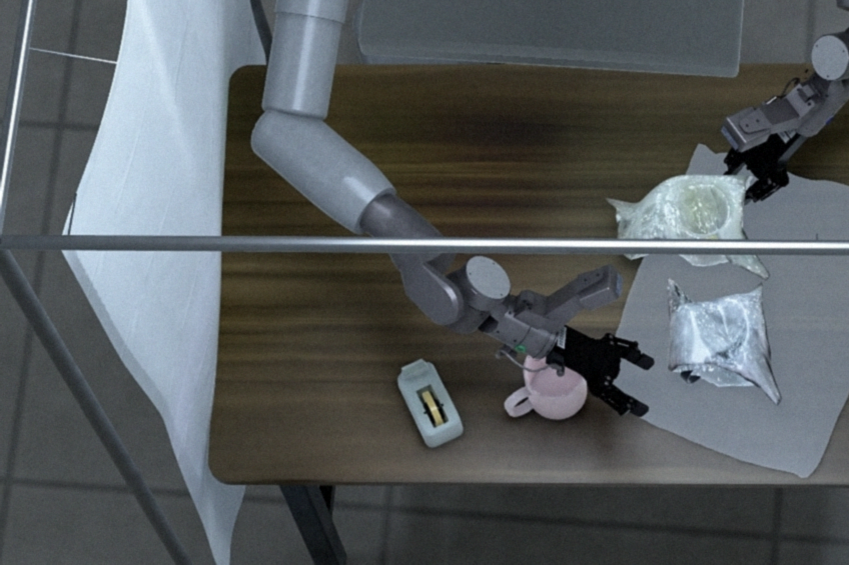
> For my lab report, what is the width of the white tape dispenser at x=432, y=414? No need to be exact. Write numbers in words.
Five centimetres.
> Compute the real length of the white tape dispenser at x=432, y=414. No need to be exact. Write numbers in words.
Eleven centimetres.
